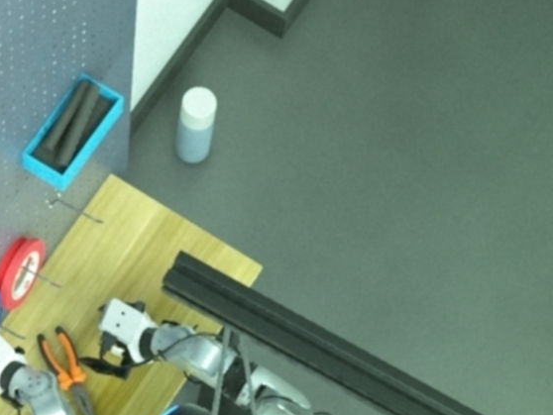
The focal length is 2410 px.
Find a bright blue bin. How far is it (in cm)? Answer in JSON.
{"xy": [55, 179], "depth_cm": 334.8}
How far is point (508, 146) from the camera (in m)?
4.66
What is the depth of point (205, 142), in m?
4.54
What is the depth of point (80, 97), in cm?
336.9
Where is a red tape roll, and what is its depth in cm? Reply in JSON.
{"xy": [30, 249], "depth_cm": 356.3}
